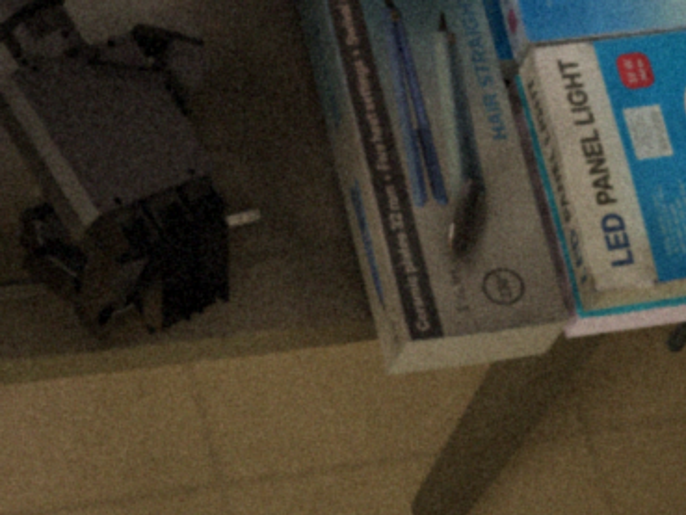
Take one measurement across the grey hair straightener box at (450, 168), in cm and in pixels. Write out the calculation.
True span ~ 11.7 cm
Endpoints: (344, 195), (522, 151)
Apparent span = sqrt((522 - 344)**2 + (195 - 151)**2) = 183 px
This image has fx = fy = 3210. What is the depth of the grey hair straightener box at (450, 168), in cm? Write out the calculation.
Distance = focal length * true span / apparent span = 3210 * 11.7 / 183 = 205.2 cm
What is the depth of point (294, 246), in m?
2.049
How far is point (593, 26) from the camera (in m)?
2.091
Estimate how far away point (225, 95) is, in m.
2.080
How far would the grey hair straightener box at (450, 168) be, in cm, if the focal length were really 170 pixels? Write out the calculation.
Distance = focal length * true span / apparent span = 170 * 11.7 / 183 = 10.9 cm
